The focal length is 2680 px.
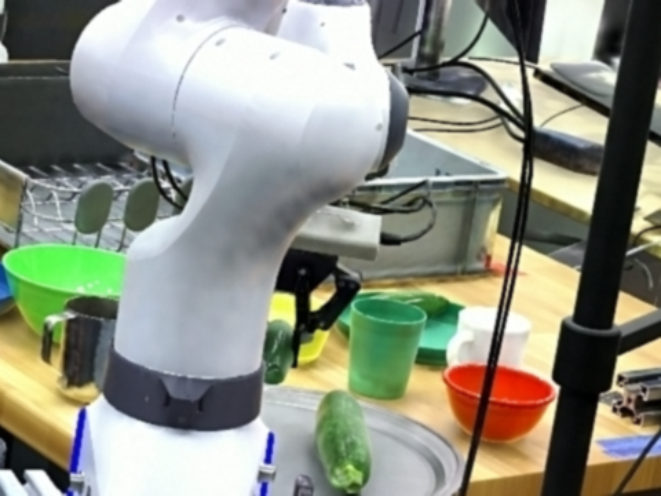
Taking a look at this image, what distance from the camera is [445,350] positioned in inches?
107.02

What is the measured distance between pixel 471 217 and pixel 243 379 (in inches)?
44.23

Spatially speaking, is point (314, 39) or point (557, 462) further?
point (314, 39)

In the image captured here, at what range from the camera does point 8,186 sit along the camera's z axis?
2771mm

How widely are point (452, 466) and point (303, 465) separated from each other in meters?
0.139

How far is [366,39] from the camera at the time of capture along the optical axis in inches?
89.64

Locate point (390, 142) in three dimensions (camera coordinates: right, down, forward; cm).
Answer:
(5.0, -8.8, 223.4)

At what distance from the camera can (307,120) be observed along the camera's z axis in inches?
72.18

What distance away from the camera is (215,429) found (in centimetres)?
192.9

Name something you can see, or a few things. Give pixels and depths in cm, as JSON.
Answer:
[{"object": "green cup", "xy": [398, 325], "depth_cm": 257.9}]

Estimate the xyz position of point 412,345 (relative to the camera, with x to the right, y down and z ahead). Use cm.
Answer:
(8.0, 9.4, 259.8)

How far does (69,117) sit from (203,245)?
3.888 feet

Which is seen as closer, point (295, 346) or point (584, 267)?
point (584, 267)

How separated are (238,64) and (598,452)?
0.825 metres

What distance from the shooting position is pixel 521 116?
12.546 ft

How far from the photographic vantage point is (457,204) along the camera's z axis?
3034 millimetres

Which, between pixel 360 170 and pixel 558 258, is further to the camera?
pixel 558 258

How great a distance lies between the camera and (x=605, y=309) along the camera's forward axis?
1.795m
